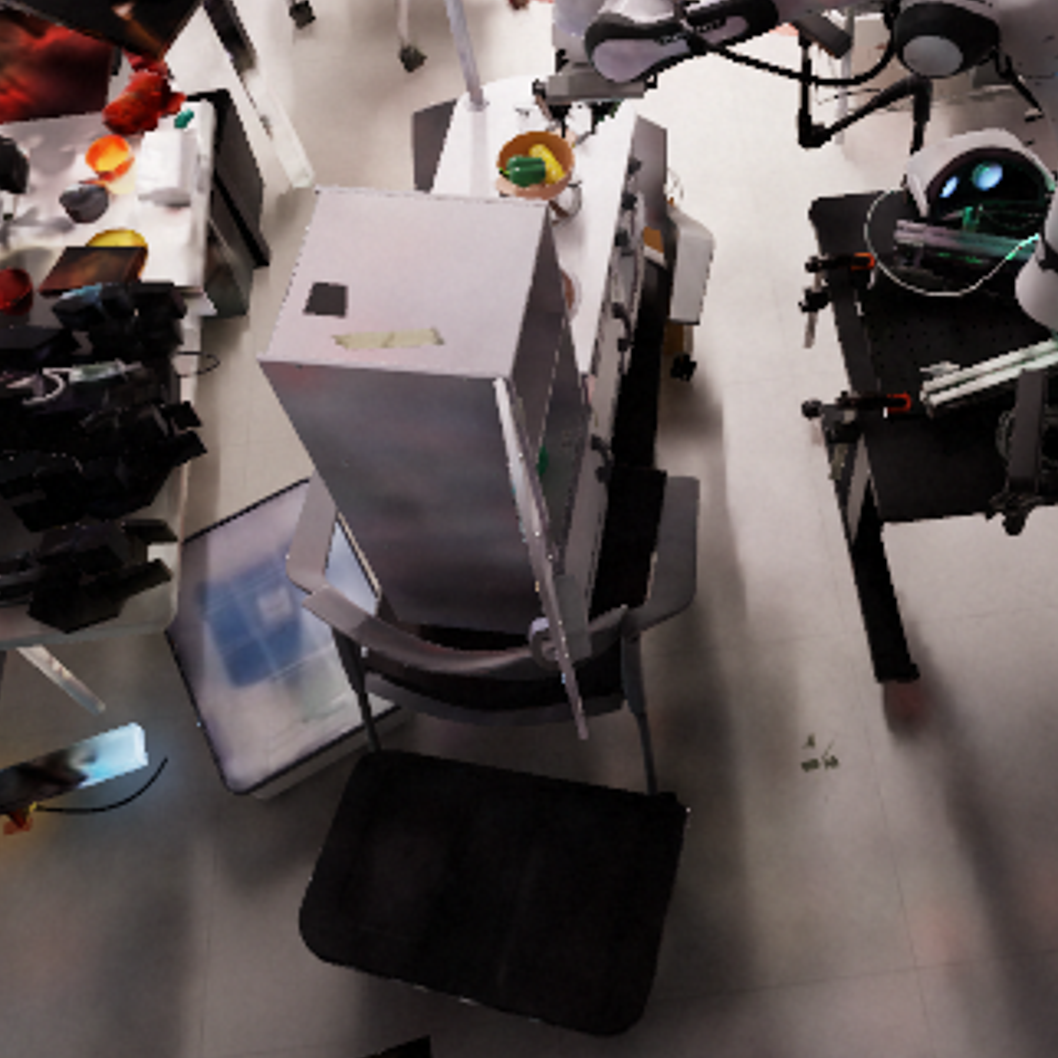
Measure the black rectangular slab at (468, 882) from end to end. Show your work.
Actual size ≈ 55.7 cm
Endpoints: (322, 850), (666, 925)
Apparent size = √((666 − 322)² + (925 − 850)²) = 352 px
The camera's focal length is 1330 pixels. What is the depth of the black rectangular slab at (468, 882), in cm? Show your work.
Depth = focal length × actual size / apparent size = 1330 × 55.7 / 352 = 210.5 cm
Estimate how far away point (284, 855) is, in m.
2.40
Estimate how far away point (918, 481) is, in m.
1.91
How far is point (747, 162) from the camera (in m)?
3.31
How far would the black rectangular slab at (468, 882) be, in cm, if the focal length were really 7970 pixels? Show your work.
Depth = focal length × actual size / apparent size = 7970 × 55.7 / 352 = 1261.2 cm
